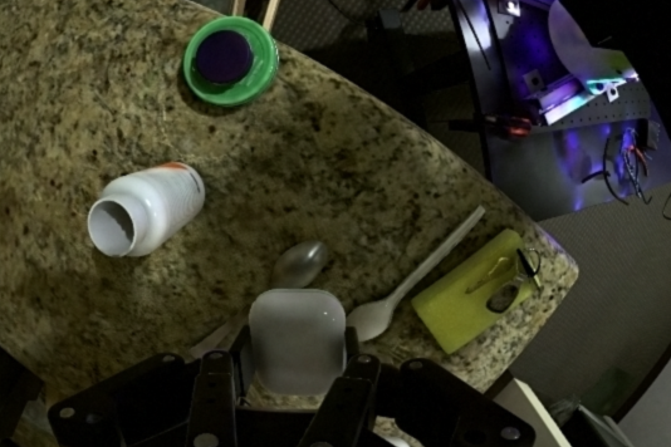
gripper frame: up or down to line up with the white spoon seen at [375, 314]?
down
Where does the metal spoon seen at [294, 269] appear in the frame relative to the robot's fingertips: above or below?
above
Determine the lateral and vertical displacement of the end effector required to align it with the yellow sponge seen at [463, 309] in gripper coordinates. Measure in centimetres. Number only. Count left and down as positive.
[-13.6, +2.0]
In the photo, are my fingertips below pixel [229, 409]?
no
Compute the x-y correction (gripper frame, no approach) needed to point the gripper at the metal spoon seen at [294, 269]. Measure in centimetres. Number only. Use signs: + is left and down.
[+1.1, -1.9]
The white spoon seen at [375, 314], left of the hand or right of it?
right
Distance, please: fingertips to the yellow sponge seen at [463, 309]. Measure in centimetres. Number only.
17.6
